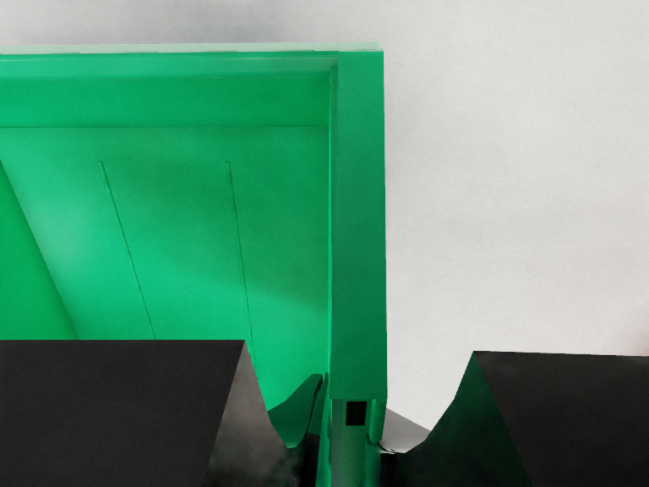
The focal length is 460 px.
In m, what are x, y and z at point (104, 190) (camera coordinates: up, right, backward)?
(0.016, -0.068, -0.141)

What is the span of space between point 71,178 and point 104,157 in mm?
14

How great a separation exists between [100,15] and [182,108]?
105 mm

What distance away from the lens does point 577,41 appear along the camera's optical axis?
175mm

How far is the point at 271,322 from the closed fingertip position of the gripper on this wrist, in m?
0.043

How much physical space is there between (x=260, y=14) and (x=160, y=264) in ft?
0.342

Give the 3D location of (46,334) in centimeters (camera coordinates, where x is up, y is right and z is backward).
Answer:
(-3.2, -9.7, -16.0)

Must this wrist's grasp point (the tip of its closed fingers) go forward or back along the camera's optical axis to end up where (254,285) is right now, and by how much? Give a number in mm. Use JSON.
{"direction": "forward", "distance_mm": 25}

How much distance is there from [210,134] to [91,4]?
103 millimetres

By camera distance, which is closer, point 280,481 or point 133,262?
point 280,481

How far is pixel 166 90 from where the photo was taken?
106 millimetres

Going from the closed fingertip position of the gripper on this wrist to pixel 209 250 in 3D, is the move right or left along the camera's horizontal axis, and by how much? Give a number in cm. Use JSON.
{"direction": "left", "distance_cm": 4.0}

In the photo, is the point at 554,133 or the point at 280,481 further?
the point at 554,133

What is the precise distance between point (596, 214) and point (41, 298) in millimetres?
236

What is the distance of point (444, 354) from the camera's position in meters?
0.283

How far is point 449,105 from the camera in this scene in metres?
0.193

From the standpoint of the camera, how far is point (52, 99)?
11.0 cm

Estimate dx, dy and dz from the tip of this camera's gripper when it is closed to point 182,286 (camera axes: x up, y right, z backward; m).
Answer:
(0.024, -0.052, -0.026)

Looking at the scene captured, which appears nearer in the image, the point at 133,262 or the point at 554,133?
the point at 133,262

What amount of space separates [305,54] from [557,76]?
0.136 meters

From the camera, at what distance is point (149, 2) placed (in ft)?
0.590

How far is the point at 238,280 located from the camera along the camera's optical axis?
0.160 m

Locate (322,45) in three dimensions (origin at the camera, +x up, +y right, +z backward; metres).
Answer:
(0.043, 0.000, -0.098)

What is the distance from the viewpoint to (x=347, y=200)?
8.2cm

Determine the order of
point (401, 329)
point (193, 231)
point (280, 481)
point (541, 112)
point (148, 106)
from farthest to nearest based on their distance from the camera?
point (401, 329), point (541, 112), point (193, 231), point (148, 106), point (280, 481)

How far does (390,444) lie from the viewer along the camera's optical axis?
0.243 ft

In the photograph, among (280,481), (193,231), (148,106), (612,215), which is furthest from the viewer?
(612,215)
